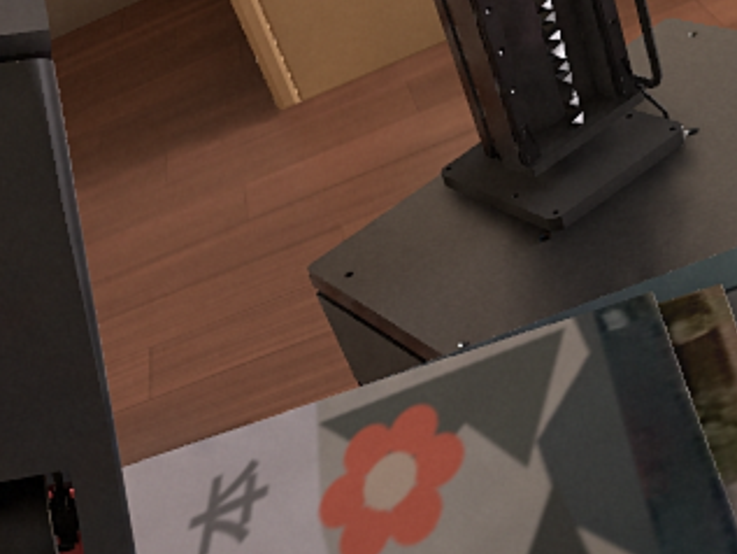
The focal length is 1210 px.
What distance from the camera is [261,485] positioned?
45.3 cm

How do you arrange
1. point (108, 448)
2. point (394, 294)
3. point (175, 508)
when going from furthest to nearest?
point (394, 294), point (175, 508), point (108, 448)

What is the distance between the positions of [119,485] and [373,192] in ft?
6.680

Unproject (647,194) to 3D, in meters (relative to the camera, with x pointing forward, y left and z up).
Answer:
(1.171, -0.257, 0.075)

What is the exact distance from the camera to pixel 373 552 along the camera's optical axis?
0.405 meters

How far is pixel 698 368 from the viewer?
1.426 ft

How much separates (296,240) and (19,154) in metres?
1.993

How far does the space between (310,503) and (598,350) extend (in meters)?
0.118

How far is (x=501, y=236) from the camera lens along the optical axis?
120.0cm

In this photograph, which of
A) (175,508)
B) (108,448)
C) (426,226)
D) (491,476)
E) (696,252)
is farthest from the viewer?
(426,226)

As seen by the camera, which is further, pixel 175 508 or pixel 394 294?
pixel 394 294

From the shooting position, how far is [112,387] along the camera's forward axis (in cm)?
200.8

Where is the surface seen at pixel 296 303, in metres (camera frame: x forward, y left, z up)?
(2.017, 0.120, -0.045)

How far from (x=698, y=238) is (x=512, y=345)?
0.665 meters

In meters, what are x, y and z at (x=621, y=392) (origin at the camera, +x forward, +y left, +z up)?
(0.429, -0.087, -0.040)

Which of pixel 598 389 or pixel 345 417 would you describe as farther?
pixel 345 417

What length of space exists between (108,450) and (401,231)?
108.0cm

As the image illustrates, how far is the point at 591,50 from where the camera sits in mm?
1209

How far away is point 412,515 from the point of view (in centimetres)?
41.3

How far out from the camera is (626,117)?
126.8 centimetres

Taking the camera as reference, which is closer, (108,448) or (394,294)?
(108,448)

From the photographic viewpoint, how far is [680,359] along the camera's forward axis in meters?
0.442

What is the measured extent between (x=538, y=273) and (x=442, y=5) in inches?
10.91
